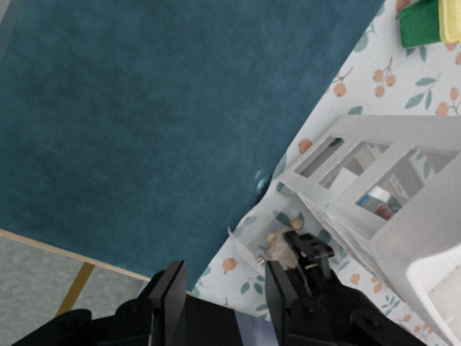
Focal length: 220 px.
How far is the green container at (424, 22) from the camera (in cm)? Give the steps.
Real size ≈ 5.3 cm
Edges: (399, 25), (439, 22)
Size in pixels = √((439 − 399)² + (25 − 22)²) = 40 px
Distance from the camera = focal length × real size ÷ size in pixels = 220 × 5.3 ÷ 40 = 29.1 cm
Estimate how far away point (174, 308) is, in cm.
9.7
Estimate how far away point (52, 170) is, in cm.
27.6
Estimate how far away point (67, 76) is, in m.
0.254
